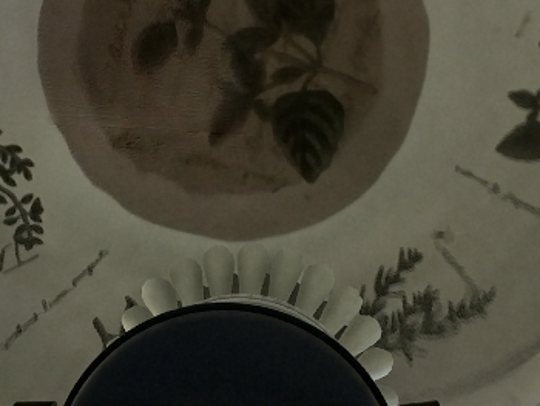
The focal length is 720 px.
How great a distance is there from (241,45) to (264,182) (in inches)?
2.15

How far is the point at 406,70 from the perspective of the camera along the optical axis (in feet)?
0.93

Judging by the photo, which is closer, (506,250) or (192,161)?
(506,250)

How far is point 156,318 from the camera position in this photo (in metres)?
0.12

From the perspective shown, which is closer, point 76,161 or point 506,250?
point 506,250

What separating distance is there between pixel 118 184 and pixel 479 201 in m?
0.14

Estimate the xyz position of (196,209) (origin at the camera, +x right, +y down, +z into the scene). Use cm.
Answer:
(-2.9, 0.2, 28.3)

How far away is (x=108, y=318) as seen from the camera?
272mm

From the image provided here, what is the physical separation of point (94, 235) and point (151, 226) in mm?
22

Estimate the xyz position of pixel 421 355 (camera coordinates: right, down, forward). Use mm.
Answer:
(53, 53, 253)

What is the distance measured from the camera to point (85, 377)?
0.12 m

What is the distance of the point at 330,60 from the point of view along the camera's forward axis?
11.13 inches

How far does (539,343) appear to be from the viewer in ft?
0.77

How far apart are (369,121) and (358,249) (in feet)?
0.16

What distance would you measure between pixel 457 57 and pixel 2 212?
0.606 feet

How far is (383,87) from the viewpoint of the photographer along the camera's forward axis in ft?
0.93

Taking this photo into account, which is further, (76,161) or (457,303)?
(76,161)

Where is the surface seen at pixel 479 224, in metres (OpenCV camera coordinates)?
(0.078, 0.008, 0.269)

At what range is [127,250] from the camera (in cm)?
28.1

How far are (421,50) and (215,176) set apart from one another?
94 mm

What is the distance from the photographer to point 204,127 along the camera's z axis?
11.16 inches
